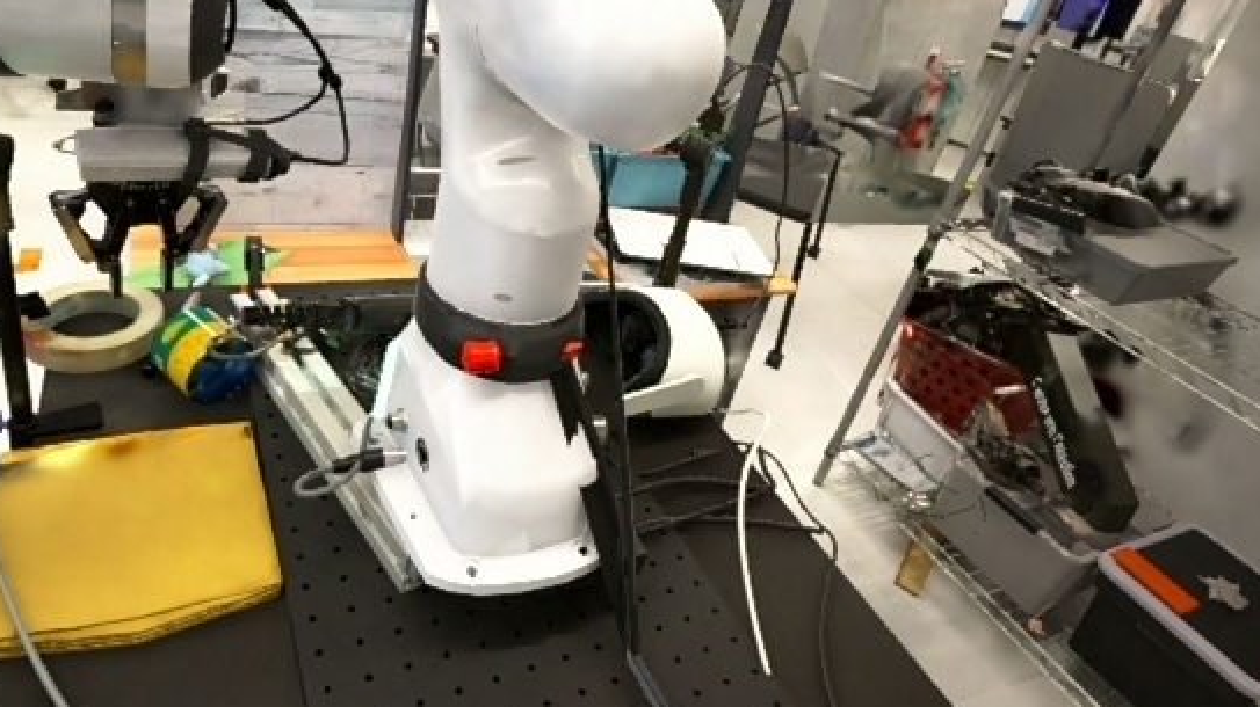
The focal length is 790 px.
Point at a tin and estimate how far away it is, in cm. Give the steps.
Location: (182, 353)
Edge pixels: (167, 320), (238, 391)
Span in pixels = sqrt((238 - 167)^2 + (391 - 320)^2) = 100 px
Real span: about 8.6 cm
Depth = focal length * real span / span in pixels = 790 * 8.6 / 100 = 67.9 cm
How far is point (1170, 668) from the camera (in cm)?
129.7
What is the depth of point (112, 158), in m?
0.572
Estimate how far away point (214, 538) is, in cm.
54.9
